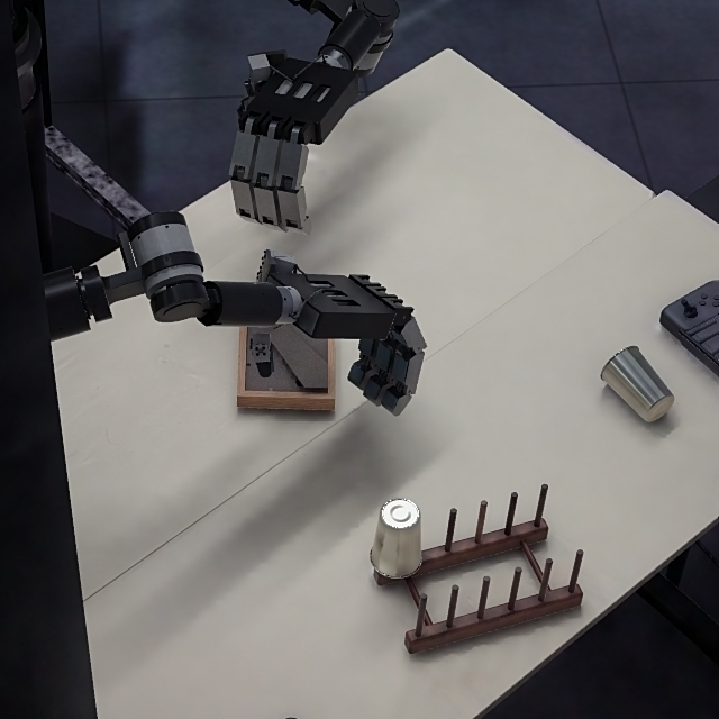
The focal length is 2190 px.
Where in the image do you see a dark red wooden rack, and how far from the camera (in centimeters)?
[481,542], 255.4 centimeters

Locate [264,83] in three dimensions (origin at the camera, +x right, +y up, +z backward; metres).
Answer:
(-0.120, 0.349, -2.774)

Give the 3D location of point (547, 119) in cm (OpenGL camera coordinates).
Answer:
(26.4, 33.6, -307.1)

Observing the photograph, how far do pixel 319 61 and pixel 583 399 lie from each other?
0.543m

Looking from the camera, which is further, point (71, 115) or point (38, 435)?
point (71, 115)

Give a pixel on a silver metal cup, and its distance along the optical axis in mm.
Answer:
(652,402), 2686 mm

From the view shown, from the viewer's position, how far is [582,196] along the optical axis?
2976mm

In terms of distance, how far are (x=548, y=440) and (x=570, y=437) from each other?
2.8 centimetres

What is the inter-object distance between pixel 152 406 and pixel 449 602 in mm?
486

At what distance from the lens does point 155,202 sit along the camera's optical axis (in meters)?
4.000

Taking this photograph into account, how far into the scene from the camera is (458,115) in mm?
3067

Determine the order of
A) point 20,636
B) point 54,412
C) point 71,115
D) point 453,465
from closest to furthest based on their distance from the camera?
point 54,412 < point 20,636 < point 453,465 < point 71,115

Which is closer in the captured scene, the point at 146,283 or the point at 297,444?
the point at 146,283

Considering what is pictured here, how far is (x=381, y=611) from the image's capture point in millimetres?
2513

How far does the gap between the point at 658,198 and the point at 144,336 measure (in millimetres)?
738

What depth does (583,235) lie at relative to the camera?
2927 mm

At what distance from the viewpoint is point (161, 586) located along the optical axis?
2517mm

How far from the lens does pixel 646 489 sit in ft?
8.700

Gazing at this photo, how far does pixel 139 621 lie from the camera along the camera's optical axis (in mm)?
2484
